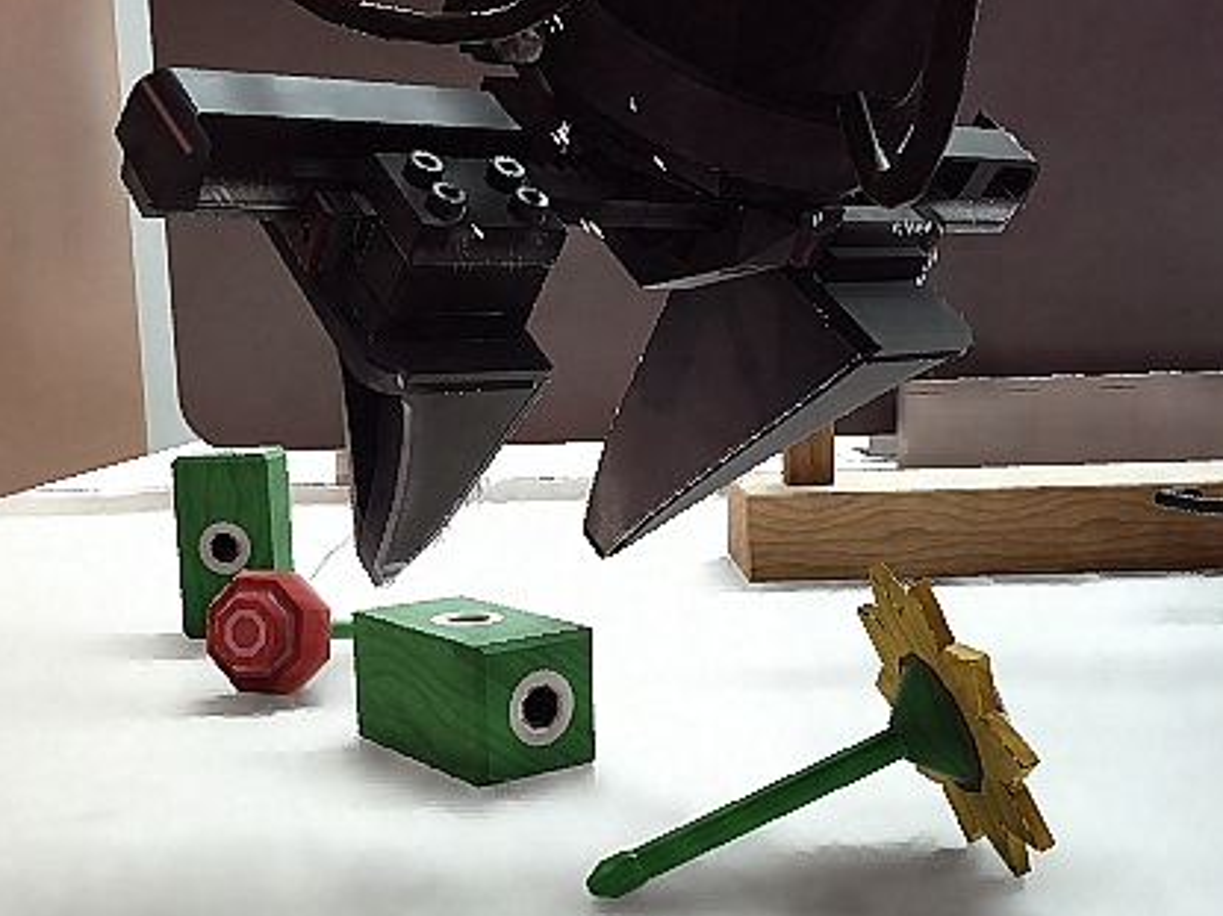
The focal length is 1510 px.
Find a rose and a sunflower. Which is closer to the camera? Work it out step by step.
Rose: pixel (246, 619), depth ≈ 36.1 cm
Sunflower: pixel (950, 737), depth ≈ 23.0 cm
Depths: 23.0 < 36.1
Answer: sunflower
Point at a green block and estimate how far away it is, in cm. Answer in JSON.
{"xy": [531, 693], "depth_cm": 30.4}
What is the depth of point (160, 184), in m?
0.186
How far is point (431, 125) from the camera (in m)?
0.206
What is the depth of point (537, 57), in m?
0.202
